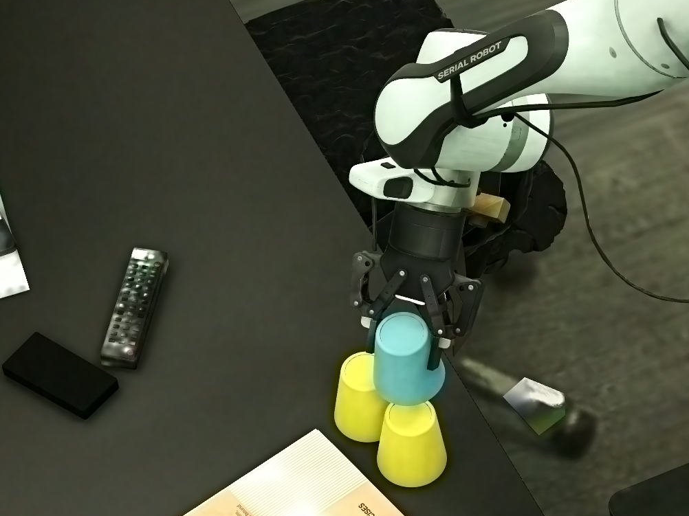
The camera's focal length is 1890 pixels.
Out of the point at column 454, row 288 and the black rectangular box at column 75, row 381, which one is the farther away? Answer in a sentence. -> Measured from the camera, the farther of the point at column 454, row 288 and the black rectangular box at column 75, row 381 is the point at column 454, row 288.
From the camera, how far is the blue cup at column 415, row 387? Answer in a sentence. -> In camera coordinates, the blue cup at column 415, row 387 has a depth of 1.99 meters.
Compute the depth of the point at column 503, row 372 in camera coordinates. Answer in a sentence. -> Looking through the camera, the point at column 503, row 372 is about 3.10 meters away.
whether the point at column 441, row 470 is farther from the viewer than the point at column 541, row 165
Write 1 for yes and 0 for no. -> 0
